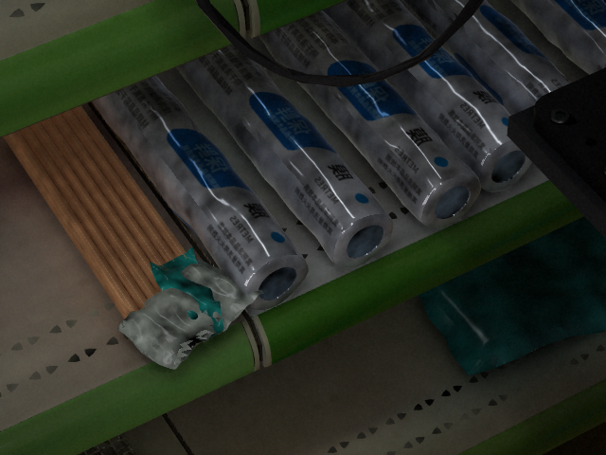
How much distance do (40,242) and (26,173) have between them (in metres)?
0.061

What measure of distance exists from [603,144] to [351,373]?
64.2 centimetres

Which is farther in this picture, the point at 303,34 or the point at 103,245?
the point at 303,34

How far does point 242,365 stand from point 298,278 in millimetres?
62

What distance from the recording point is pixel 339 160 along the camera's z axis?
3.773ft

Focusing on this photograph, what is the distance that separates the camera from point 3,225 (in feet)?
3.847

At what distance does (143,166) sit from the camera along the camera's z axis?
1.177 meters

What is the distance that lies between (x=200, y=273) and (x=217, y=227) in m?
0.031

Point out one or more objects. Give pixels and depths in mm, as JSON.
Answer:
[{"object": "cylindrical plastic pack", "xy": [348, 245], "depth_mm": 1123}]

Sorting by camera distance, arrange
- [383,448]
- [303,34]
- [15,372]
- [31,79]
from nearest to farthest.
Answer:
[31,79] → [15,372] → [303,34] → [383,448]

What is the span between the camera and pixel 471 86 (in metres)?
1.184

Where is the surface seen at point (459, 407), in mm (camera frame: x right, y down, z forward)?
(118, 135, 1410)

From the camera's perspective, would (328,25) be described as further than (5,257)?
Yes

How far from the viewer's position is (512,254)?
148.9 cm

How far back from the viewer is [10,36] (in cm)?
88.5

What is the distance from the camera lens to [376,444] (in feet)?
4.554

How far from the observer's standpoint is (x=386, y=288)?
3.769 feet

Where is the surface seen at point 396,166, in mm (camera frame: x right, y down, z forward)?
(58, -38, 1156)
